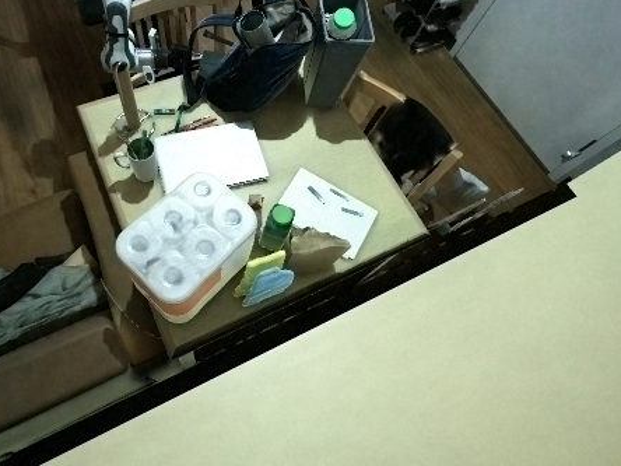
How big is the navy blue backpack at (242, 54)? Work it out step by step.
Real size ≈ 49.9 cm
Endpoints: (190, 107), (296, 1)
Apparent size = √((296 − 190)² + (107 − 1)²) = 150 px
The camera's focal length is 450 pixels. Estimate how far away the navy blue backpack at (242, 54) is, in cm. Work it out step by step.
Depth = focal length × real size ÷ apparent size = 450 × 49.9 ÷ 150 = 149.7 cm
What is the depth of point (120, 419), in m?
1.822
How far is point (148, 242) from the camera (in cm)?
106.4
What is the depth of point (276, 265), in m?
1.199
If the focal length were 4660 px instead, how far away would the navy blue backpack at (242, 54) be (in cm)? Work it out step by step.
Depth = focal length × real size ÷ apparent size = 4660 × 49.9 ÷ 150 = 1550.2 cm
